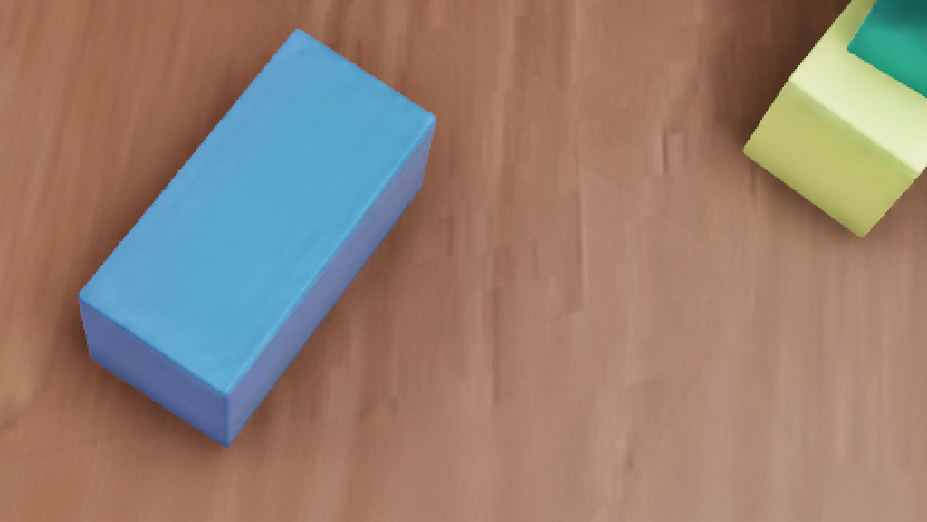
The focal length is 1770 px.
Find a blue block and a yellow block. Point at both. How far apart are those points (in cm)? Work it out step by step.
Blue block: pixel (277, 191), depth ≈ 28.6 cm
Yellow block: pixel (821, 133), depth ≈ 31.0 cm
Gap across the image ≈ 9.3 cm
Depth gap = 31.0 − 28.6 = 2.4 cm
Straight-line distance = √(gap across the image² + depth gap²) = √(9.3² + 2.4²) = 9.6 cm
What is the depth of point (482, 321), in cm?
31.2
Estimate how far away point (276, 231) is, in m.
0.28
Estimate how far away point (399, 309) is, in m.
0.31
